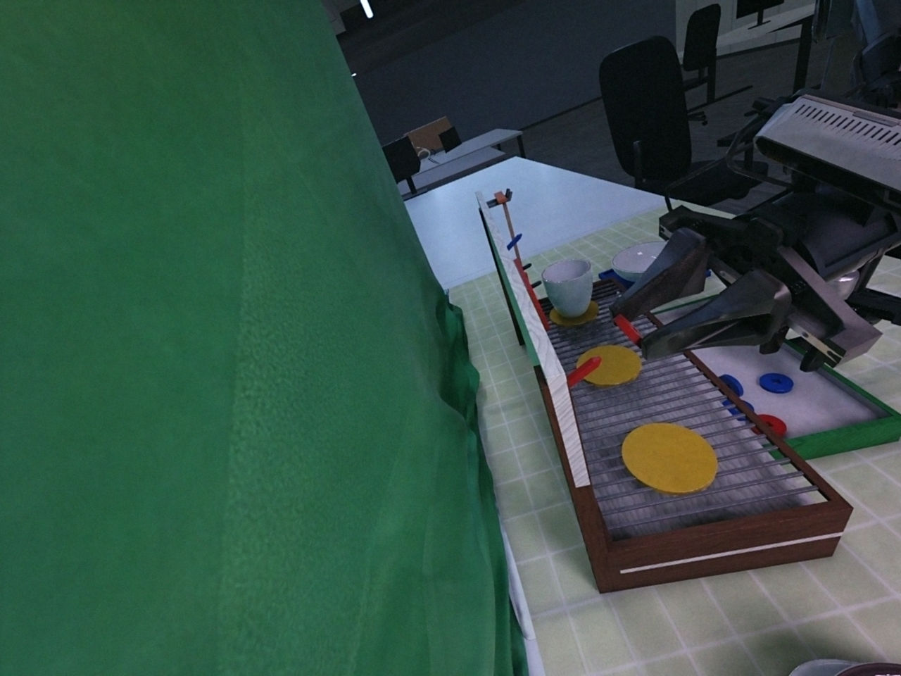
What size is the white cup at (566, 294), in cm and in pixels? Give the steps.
Real size ≈ 9.1 cm
Opposite edges: (566, 260), (566, 317)
Size in pixels = 317 − 260 = 57 px
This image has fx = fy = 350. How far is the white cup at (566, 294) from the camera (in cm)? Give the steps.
Depth = focal length × real size ÷ size in pixels = 350 × 9.1 ÷ 57 = 55.9 cm
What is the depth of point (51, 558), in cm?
8.0
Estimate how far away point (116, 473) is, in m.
0.10
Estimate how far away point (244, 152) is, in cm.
19.7
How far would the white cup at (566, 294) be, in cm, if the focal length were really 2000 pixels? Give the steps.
Depth = focal length × real size ÷ size in pixels = 2000 × 9.1 ÷ 57 = 319.3 cm
